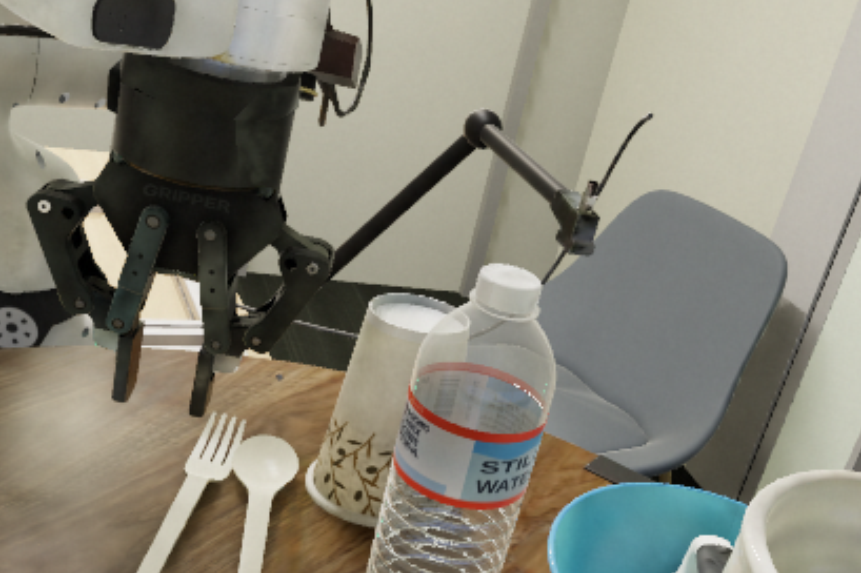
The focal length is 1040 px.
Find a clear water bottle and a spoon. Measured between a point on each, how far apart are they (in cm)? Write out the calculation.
Clear water bottle: pixel (451, 536), depth: about 45.9 cm
Spoon: pixel (259, 468), depth: about 61.0 cm
Gap across the image: about 12.5 cm
Depth gap = 61.0 - 45.9 = 15.1 cm
Distance = sqrt(gap across the image^2 + depth gap^2) = sqrt(12.5^2 + 15.1^2) = 19.6 cm
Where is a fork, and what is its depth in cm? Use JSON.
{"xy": [163, 542], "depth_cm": 52.5}
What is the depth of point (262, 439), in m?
0.62
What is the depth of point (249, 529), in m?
0.55
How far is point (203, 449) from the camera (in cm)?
60.9
